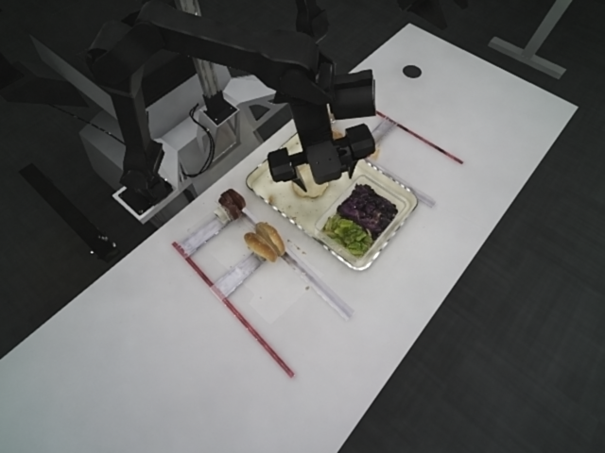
closer to camera (the lettuce leaf at (x=351, y=233) vs pixel (x=557, y=173)) = The lettuce leaf at (x=351, y=233).
distance pixel (x=187, y=326) to pixel (x=374, y=377) = 15.4 in.
viewer distance to pixel (x=374, y=377) = 25.4 in.
the clear plastic holder at (x=222, y=287) depth value = 28.2 in.
distance from camera to the sesame bun at (x=253, y=238) = 27.2 in.
Euclidean the sesame bun at (x=253, y=238)–the clear plastic holder at (x=222, y=287) = 5.2 in.
